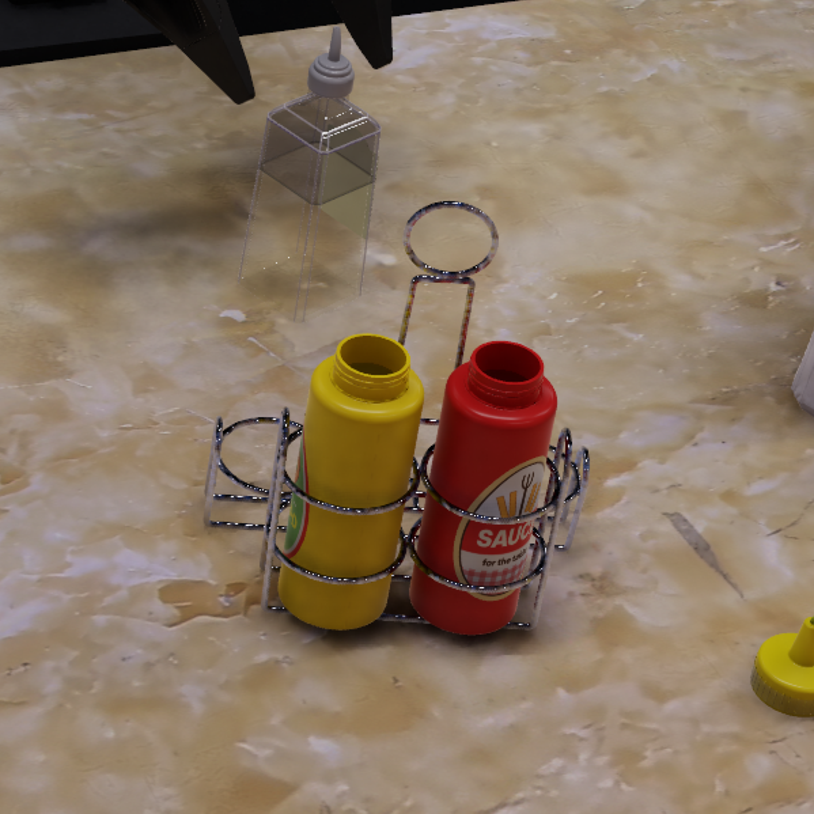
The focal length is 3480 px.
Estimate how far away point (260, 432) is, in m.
1.566
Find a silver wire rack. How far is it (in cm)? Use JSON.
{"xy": [559, 500], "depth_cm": 144.5}
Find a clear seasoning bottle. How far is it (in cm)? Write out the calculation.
Location: (313, 152)
Edge pixels: (252, 197), (370, 217)
Span in pixels = √((370 - 252)² + (217 - 197)²) = 120 px
True span ≈ 5.6 cm
Distance = focal length · true span / span in pixels = 3480 · 5.6 / 120 = 162.4 cm
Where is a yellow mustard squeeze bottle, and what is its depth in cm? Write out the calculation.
Location: (382, 404)
Edge pixels: (305, 411), (418, 430)
Span in pixels = √((418 - 305)² + (430 - 411)²) = 115 px
True span ≈ 4.6 cm
Distance = focal length · true span / span in pixels = 3480 · 4.6 / 115 = 139.2 cm
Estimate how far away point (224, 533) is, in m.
1.504
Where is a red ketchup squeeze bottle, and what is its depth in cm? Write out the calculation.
Location: (500, 393)
Edge pixels: (440, 417), (550, 439)
Span in pixels = √((550 - 440)² + (439 - 417)²) = 112 px
True span ≈ 4.6 cm
Distance = focal length · true span / span in pixels = 3480 · 4.6 / 112 = 142.9 cm
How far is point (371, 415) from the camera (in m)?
1.396
